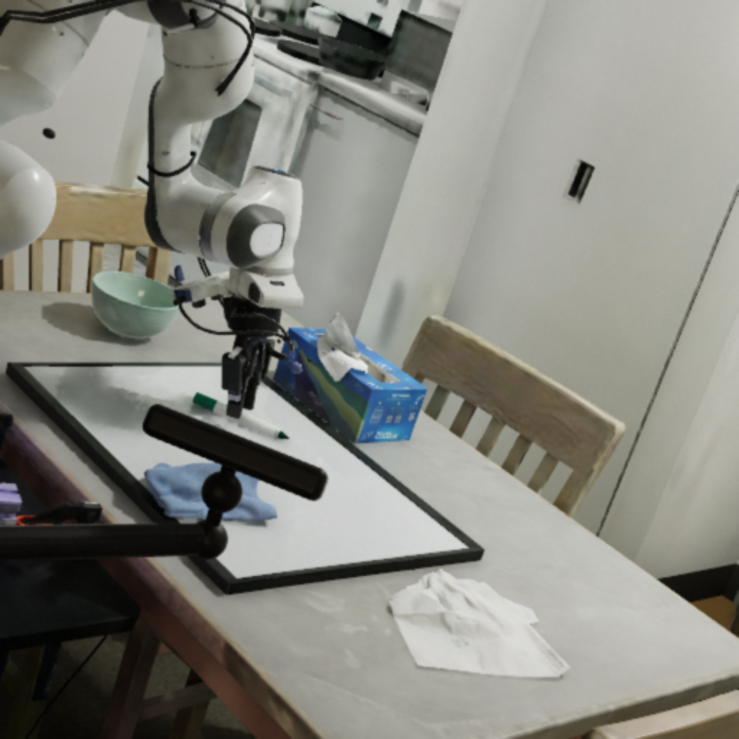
* **nearest pick (the point at (67, 596), the white marker at pixel (272, 429)):** point at (67, 596)
* **excess range of the point at (612, 303) relative to the white tissue at pixel (335, 326) (m):** 1.4
* **estimated depth of the white cloth at pixel (456, 625) (m):** 1.7
